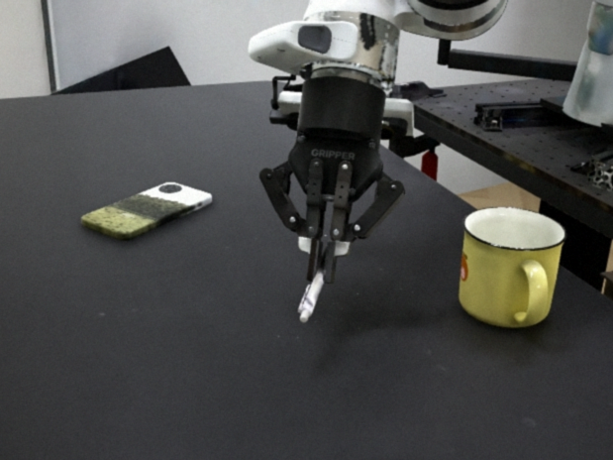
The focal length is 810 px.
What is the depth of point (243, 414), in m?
0.62
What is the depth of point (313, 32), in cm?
66.6
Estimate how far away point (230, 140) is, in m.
1.22
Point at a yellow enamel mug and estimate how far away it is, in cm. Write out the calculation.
Position in the image: (489, 273)
Endpoints: (461, 264), (557, 269)
Span in the image = √((557 - 461)² + (269 - 264)²) = 96 px
Physical span ≈ 8.6 cm
Distance from the camera = focal length · physical span / span in the image = 810 · 8.6 / 96 = 72.6 cm
